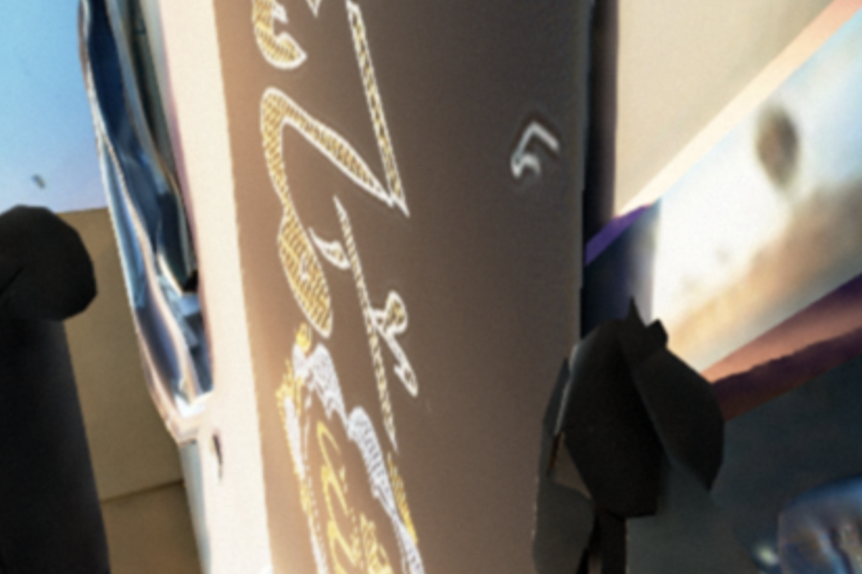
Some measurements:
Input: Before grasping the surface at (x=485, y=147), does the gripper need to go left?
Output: Nope.
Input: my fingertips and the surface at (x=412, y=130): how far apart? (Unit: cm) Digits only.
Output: 9.5
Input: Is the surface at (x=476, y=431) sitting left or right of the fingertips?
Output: right
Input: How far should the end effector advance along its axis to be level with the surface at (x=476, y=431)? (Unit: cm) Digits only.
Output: 5.0
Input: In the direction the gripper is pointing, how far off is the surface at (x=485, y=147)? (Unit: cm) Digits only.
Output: 6.0
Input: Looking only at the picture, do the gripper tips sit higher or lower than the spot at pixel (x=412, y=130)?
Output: Lower.
